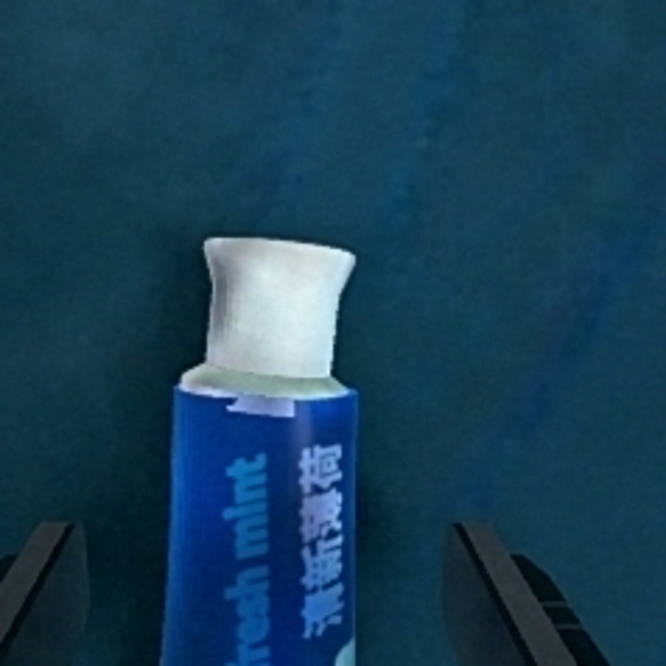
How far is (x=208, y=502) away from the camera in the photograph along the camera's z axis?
0.10 metres

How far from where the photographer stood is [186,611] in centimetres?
10.1

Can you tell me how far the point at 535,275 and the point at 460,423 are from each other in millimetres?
40

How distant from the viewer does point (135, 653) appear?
4.95 inches

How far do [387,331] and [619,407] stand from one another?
0.06 metres

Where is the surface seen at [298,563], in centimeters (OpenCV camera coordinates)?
(-0.7, 3.8, 9.9)

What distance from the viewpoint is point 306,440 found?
0.10 metres

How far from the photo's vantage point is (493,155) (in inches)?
5.31

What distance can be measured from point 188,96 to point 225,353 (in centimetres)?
6.9

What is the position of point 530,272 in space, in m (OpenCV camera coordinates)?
(0.046, -0.016, 0.136)

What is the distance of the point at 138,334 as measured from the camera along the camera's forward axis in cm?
12.4

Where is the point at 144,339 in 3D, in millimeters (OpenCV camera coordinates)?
(-46, 1, 124)

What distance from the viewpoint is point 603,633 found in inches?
5.49

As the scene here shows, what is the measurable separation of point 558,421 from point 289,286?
7.7 cm

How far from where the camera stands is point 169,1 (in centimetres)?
12.3

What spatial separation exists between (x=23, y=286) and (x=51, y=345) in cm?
1.6

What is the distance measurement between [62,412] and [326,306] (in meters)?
0.07

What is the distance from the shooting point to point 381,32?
0.13m
